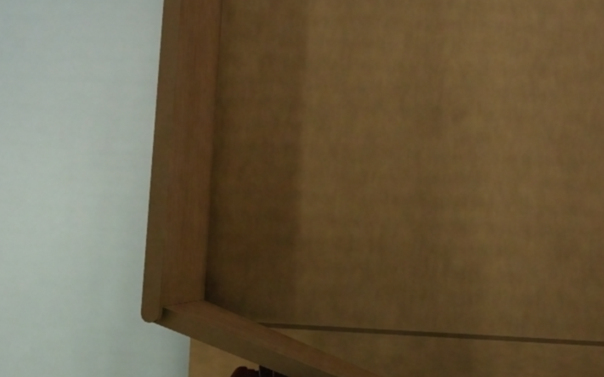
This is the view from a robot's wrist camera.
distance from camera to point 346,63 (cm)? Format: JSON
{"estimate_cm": 17.4}
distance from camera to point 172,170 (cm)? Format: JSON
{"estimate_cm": 11.3}
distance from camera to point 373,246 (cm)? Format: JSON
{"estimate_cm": 16.9}
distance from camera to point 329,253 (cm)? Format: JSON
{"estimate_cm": 16.9}
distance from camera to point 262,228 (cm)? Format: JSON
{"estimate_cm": 16.9}
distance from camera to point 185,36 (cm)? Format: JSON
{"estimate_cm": 12.0}
